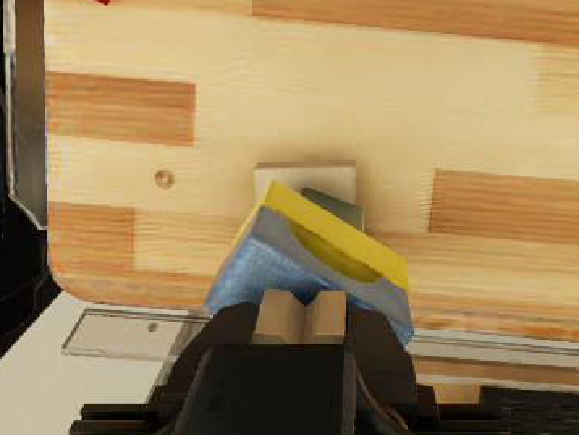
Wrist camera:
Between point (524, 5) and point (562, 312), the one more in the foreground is point (524, 5).
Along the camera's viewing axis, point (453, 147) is 29.9 cm out.
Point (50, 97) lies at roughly 30.8 cm from the camera.
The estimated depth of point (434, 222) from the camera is 31.2 cm.
